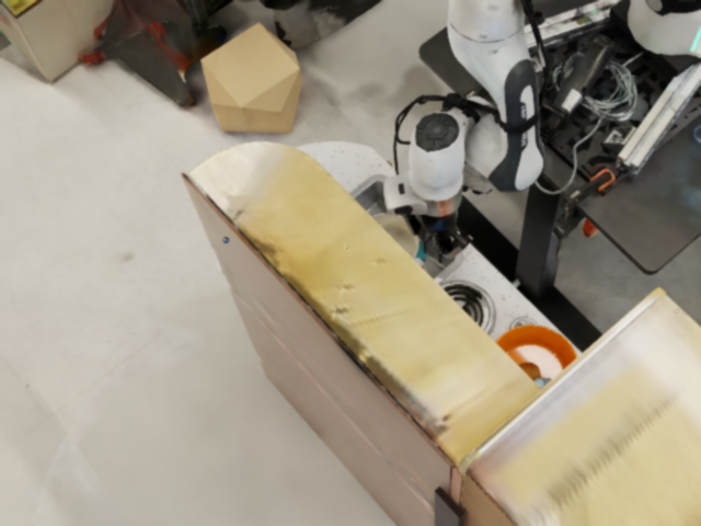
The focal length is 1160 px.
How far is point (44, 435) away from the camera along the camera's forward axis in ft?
8.79

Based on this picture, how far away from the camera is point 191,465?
8.626 feet

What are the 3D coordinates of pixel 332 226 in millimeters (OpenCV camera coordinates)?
(-27, -55, 1749)

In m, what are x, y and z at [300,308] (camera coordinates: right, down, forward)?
(-0.074, 0.068, 1.732)

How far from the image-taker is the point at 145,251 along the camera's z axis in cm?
285.5

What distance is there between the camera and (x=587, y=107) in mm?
2038

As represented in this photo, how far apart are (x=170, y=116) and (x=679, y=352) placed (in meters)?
1.75

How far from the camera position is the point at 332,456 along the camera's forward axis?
2616 mm

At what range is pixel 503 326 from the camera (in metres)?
2.12

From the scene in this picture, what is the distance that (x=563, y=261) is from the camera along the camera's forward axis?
9.099ft

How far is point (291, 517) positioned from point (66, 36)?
1.36m

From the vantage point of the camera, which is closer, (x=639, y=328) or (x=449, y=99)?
(x=639, y=328)

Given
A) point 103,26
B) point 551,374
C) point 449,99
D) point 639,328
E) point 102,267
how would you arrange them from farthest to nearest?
point 103,26, point 102,267, point 551,374, point 449,99, point 639,328

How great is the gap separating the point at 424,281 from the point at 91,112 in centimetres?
159.6

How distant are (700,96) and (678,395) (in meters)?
0.68

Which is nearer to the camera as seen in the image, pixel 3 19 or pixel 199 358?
pixel 199 358

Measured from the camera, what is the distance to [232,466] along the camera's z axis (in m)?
2.62
